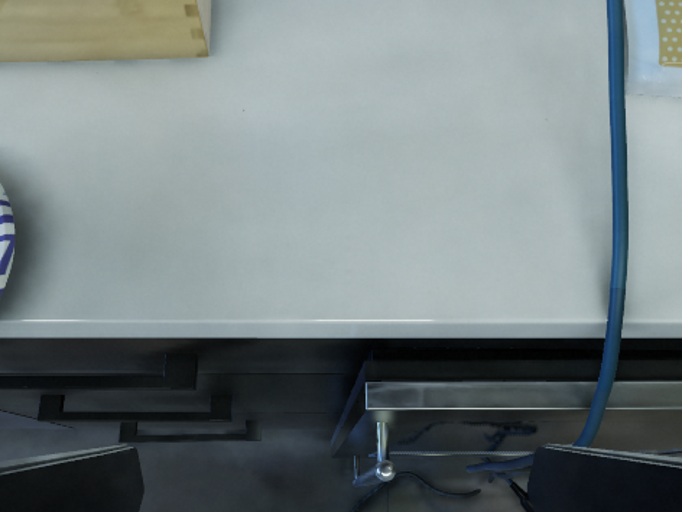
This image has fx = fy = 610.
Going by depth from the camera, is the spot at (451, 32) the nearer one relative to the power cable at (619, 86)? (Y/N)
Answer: N
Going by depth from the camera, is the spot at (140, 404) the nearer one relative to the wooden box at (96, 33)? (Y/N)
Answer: N
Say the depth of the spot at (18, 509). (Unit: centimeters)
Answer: Looks like 6.5 cm.
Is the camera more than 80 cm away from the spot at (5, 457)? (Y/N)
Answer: Y
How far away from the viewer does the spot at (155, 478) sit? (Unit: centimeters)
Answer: That's 111.8 cm.
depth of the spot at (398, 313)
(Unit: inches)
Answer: Estimated at 13.9 in.
